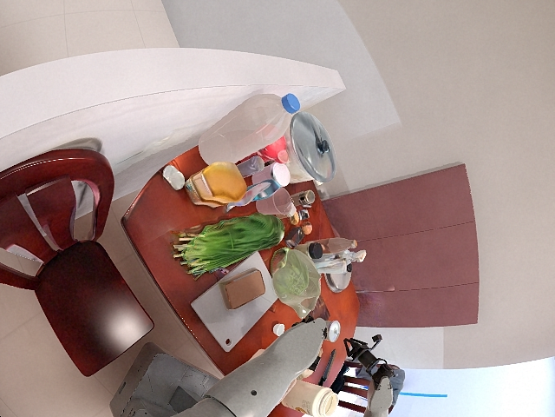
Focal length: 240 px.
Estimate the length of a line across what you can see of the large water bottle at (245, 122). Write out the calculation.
Actual span ~ 13.3 cm
Opposite edges: (235, 107), (263, 148)
Apparent span = sqrt((263 - 235)**2 + (148 - 107)**2) = 50 px
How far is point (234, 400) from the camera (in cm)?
27.9
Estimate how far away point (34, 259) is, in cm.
39.1
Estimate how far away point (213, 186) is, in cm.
59.2
